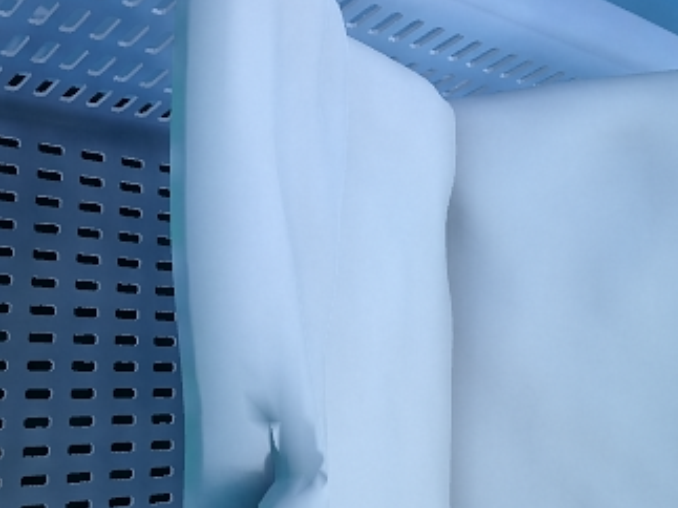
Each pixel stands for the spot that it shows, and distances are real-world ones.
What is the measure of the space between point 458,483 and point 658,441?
1.94 inches

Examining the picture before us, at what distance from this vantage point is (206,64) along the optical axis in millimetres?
124

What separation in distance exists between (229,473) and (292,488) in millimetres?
13

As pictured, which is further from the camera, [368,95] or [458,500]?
[458,500]

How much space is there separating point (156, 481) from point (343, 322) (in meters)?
0.103

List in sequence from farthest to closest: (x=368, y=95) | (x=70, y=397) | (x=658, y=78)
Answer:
(x=70, y=397), (x=658, y=78), (x=368, y=95)

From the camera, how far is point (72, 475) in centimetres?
25.5

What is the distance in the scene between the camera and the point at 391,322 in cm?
20.5

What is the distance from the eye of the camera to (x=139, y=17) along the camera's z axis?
0.692 feet

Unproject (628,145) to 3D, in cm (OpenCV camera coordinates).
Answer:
(7.2, -2.7, 22.7)

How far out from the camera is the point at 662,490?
21.4 cm

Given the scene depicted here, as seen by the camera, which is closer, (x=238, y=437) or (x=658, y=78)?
(x=238, y=437)

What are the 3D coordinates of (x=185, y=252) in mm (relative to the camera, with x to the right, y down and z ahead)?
(-21, 0, 124)

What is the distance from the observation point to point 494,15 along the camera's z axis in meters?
0.232

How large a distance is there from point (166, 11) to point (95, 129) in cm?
6.1

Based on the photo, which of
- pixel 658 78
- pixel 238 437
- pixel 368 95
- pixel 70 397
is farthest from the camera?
pixel 70 397

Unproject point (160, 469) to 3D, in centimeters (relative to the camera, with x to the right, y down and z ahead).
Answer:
(-5.3, 6.4, 27.3)

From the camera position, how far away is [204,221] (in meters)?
0.123

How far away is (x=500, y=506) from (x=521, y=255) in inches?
2.46

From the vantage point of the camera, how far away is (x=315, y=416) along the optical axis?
0.117 meters

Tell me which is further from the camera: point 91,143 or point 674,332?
point 91,143

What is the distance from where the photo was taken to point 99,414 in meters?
0.252
